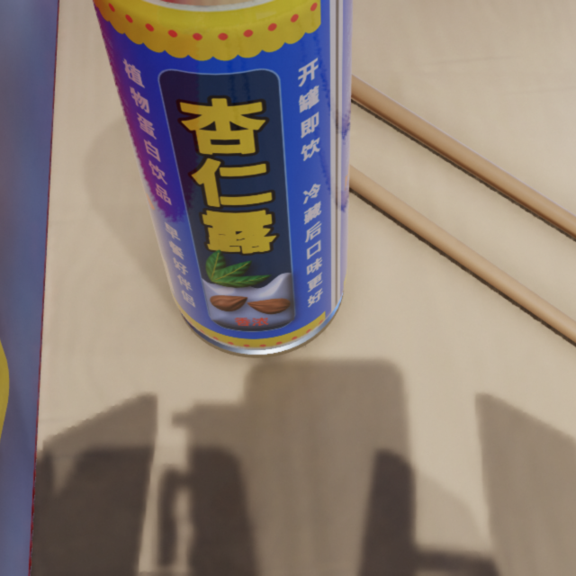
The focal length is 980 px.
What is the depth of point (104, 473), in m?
0.259
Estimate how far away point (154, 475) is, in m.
0.259
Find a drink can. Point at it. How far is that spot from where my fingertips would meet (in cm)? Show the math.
Where the fingertips would meet: at (402, 332), depth: about 10.0 cm
Drink can: at (247, 228), depth: about 22.2 cm
Forward = object depth - fingertip depth = 22.2 - 10.0 = 12.2 cm
Right of the fingertips: about -2.7 cm
Down from the fingertips: about -1.8 cm
Distance = sqrt(forward^2 + right^2 + down^2) = sqrt(12.2^2 + (-2.7)^2 + (-1.8)^2) = 12.6 cm
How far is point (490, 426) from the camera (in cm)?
26.6
